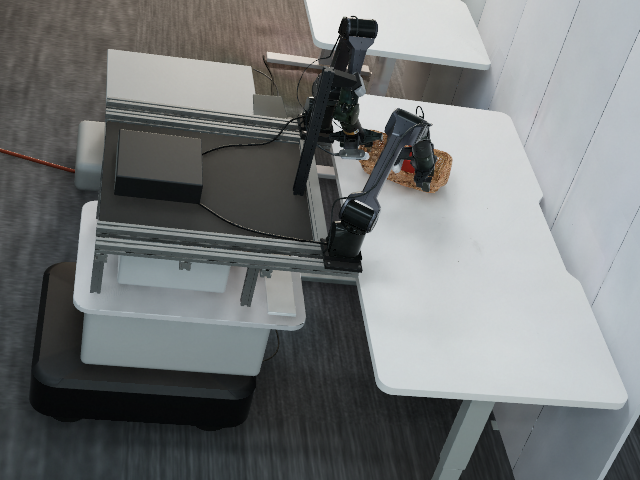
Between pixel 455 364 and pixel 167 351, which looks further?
pixel 167 351

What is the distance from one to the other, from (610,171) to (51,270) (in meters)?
1.808

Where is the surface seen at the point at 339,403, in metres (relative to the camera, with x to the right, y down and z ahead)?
(0.066, 0.552, 3.817)

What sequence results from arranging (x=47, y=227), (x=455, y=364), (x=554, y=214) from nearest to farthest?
(x=455, y=364) < (x=554, y=214) < (x=47, y=227)

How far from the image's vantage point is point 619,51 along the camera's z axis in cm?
327.5

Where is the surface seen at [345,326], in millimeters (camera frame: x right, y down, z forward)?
(93, 315, 4122)

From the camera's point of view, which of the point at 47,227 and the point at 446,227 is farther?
the point at 47,227

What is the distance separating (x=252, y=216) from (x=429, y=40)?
1458mm

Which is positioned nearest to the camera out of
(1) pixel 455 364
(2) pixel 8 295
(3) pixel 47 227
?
(1) pixel 455 364

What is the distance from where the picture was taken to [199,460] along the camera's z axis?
137.93 inches

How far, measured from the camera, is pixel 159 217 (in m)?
3.127

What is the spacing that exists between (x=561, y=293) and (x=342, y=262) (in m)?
0.687

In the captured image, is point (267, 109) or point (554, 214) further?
point (267, 109)

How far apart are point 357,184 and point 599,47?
2.760ft

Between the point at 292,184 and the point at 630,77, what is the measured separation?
1025 millimetres

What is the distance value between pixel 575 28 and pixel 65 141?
214.4 cm

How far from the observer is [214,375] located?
351.7 cm

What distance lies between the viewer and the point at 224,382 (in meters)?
3.504

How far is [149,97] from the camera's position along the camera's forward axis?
13.612 ft

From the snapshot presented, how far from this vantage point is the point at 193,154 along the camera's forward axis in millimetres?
3271

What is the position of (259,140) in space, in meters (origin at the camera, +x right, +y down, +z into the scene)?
(-0.188, -0.310, 3.525)

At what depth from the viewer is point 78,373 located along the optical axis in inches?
134.08

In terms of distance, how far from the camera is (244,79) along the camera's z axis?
4389 millimetres
